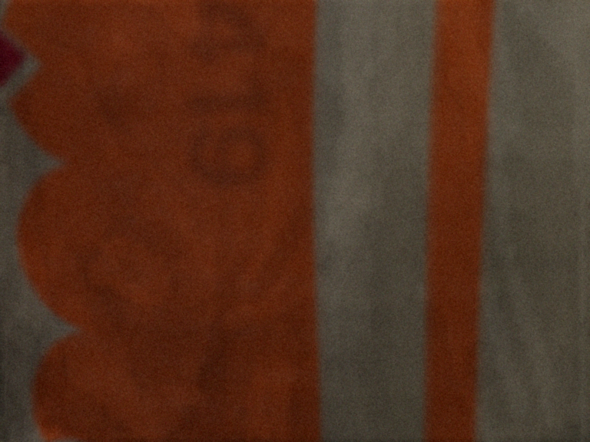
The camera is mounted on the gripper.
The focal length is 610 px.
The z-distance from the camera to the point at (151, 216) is 7.8cm.
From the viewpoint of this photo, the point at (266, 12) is 6.9cm away.
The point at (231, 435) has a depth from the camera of 7.9cm.
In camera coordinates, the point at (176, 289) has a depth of 7.8cm.
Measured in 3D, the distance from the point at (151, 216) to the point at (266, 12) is 2.9cm.
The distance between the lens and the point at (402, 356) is 7.3cm.
